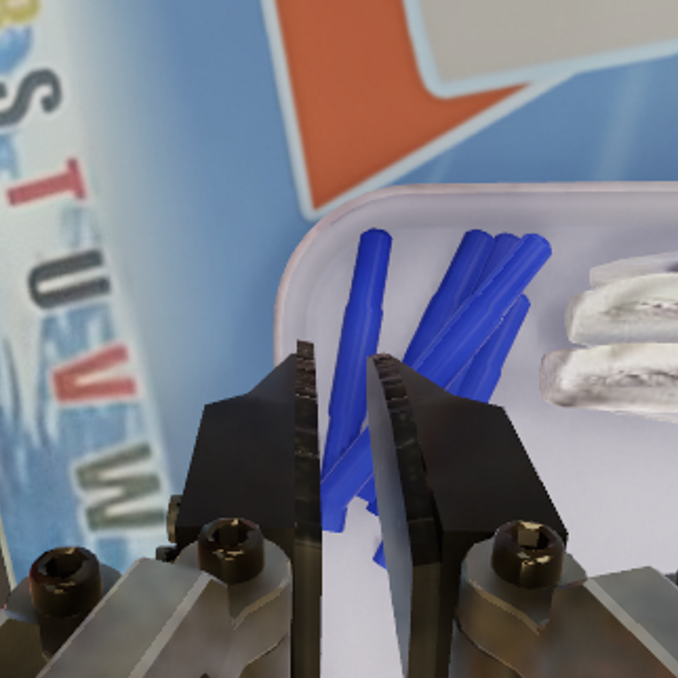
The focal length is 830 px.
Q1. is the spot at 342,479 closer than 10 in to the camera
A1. Yes.

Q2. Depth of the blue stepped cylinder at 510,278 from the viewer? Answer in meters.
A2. 0.147 m.

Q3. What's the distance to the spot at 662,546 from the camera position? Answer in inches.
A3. 6.1 in.

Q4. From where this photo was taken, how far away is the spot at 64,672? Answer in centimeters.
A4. 4.6 cm.

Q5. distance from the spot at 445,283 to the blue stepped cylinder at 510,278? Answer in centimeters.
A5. 1.2 cm.

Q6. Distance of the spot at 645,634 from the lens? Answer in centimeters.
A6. 5.2 cm.

